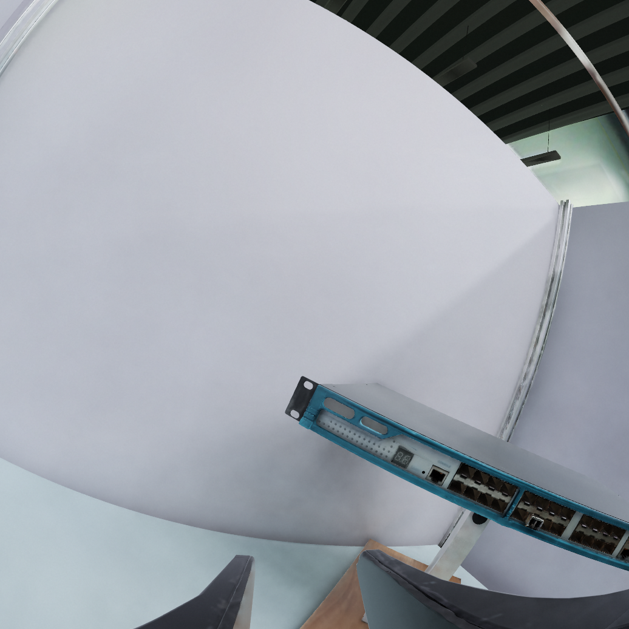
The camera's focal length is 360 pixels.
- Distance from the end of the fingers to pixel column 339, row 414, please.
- 0.229 metres
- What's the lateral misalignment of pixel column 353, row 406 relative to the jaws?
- 0.062 metres to the right
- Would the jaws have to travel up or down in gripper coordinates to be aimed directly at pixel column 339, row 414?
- down
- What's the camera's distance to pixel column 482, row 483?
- 0.237 metres
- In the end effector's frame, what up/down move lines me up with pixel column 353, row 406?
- 0.078 metres down
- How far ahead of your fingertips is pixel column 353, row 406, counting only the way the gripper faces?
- 0.203 metres
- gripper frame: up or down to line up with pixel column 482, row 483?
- down
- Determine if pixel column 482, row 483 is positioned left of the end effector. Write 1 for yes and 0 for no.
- 0
